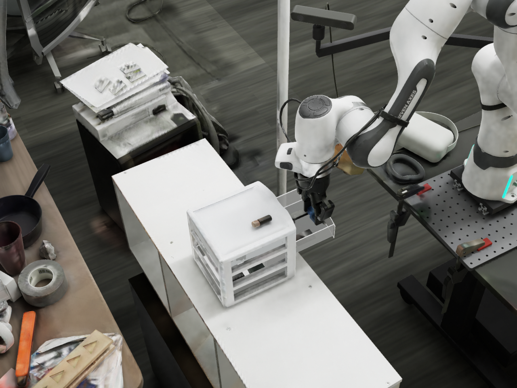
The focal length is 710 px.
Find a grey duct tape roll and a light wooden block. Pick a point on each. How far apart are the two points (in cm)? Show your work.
Grey duct tape roll: at (28, 292), depth ≈ 174.1 cm
Light wooden block: at (72, 367), depth ≈ 159.8 cm
Gap in the image plane ≈ 20.8 cm
Depth gap = 174.1 - 159.8 = 14.3 cm
Straight-line distance = sqrt(gap in the image plane^2 + depth gap^2) = sqrt(20.8^2 + 14.3^2) = 25.2 cm
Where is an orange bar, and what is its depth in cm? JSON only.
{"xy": [26, 337], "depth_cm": 167.9}
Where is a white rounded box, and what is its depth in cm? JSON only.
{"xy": [417, 133], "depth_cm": 203.3}
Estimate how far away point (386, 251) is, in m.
2.838
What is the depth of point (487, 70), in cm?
169.6
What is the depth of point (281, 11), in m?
1.835
